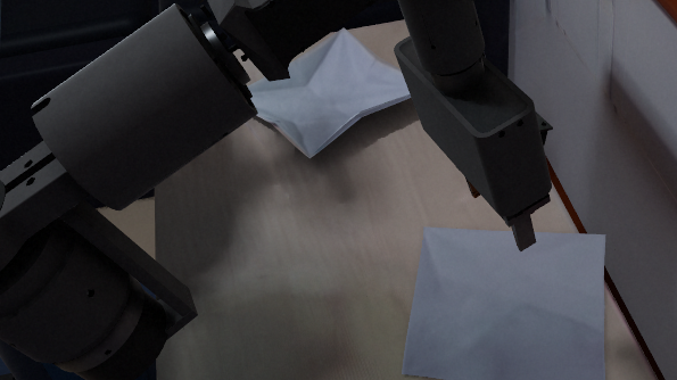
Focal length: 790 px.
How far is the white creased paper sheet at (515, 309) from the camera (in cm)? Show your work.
True size ≈ 20.8 cm
Endpoints: (412, 305), (603, 313)
Apparent size = sqrt((603 - 412)^2 + (313 - 305)^2) = 191 px
Distance = focal length * true size / apparent size = 790 * 20.8 / 191 = 86.0 cm
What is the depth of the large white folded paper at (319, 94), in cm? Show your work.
True size ≈ 18.3 cm
Endpoints: (274, 123), (380, 58)
Apparent size = sqrt((380 - 274)^2 + (123 - 58)^2) = 124 px
Distance = focal length * true size / apparent size = 790 * 18.3 / 124 = 116.6 cm
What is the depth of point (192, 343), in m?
0.85
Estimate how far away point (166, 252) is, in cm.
95.3
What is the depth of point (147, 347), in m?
0.49
